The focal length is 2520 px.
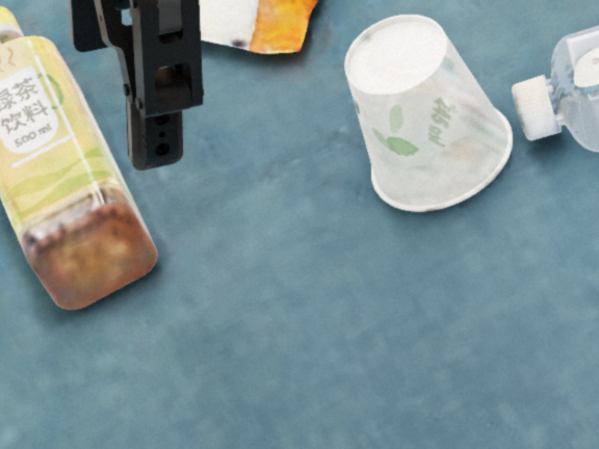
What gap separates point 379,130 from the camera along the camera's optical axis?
4.051ft

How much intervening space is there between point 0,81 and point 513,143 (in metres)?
0.278

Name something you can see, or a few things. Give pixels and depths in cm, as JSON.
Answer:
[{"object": "yellow tea bottle", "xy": [41, 184], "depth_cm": 128.4}]

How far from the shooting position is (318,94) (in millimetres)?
1346

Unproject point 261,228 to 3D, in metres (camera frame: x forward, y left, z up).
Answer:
(1.299, 0.020, -0.002)

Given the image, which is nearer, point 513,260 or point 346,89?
point 513,260

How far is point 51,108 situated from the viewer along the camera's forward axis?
1.317m

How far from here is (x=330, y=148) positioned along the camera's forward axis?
51.91 inches

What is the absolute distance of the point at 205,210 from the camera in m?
1.320

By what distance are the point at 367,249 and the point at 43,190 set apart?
0.168 meters

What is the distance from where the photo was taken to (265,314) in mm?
1262

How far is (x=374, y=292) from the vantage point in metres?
1.247

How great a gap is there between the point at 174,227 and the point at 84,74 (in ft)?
0.462

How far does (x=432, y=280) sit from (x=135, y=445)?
167 millimetres

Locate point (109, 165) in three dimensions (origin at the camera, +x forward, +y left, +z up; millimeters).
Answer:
(1288, 97, 30)

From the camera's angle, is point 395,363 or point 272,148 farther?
point 272,148

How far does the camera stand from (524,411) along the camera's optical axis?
3.846ft
